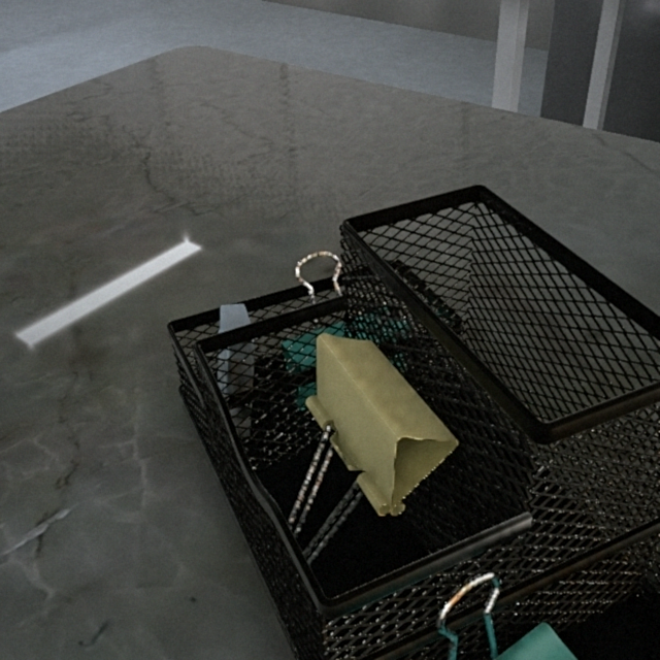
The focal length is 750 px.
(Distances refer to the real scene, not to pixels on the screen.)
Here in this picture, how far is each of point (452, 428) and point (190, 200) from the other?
1.001 ft

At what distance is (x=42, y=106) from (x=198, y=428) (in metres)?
0.425

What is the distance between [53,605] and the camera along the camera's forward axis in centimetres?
23.9

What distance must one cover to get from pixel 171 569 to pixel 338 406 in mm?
85

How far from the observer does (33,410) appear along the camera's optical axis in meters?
0.313

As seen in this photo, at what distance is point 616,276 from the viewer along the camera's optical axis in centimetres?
37.2

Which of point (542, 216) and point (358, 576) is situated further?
point (542, 216)

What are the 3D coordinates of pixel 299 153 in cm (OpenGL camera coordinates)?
(-2.1, 12.0, -50.7)

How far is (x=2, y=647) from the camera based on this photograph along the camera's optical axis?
0.749 feet

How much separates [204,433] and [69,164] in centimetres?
30.5

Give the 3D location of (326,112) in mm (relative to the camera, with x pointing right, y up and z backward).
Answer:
(-3, 163, -563)

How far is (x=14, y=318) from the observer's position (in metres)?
0.367

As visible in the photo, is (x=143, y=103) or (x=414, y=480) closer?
(x=414, y=480)

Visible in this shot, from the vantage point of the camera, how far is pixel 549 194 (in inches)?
17.47

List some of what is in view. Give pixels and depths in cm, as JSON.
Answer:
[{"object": "black mesh desk organizer", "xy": [327, 602], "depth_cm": 15.7}, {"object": "yellow binder clip", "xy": [401, 453], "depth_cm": 20.5}, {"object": "teal binder clip", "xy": [532, 645], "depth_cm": 18.8}]

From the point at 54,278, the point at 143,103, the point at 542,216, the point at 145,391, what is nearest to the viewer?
the point at 145,391

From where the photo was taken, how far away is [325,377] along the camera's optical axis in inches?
8.75

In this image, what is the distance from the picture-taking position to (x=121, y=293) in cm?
38.0
